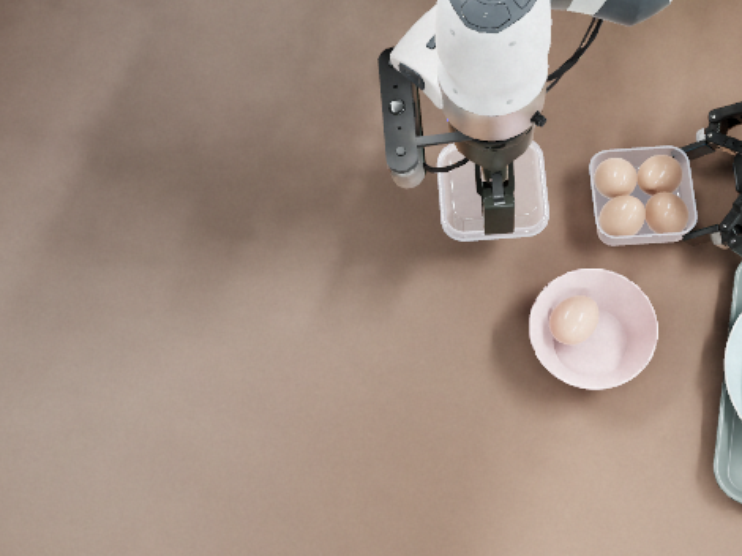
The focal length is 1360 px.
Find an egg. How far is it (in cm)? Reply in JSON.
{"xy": [569, 315], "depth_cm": 127.5}
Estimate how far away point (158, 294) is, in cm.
138.1
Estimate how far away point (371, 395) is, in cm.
131.6
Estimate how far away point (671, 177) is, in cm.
132.0
